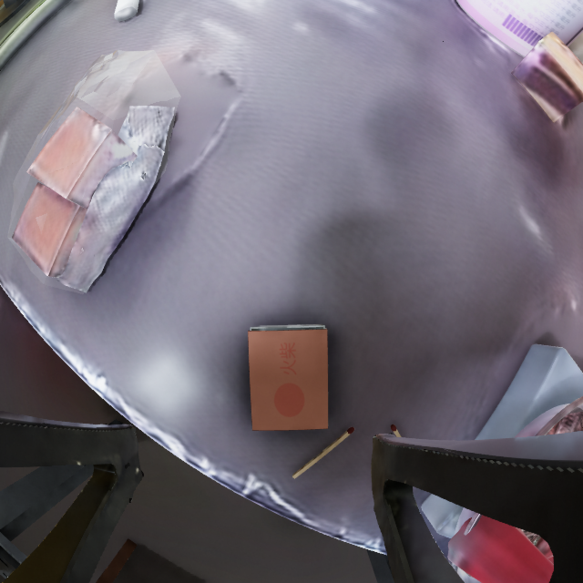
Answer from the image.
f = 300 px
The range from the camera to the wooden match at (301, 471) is 139 millimetres.
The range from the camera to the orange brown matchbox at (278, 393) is 129 millimetres.
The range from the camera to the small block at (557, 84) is 126 millimetres.
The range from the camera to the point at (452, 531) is 111 millimetres.
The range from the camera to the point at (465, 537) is 89 millimetres.
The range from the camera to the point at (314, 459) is 139 millimetres.
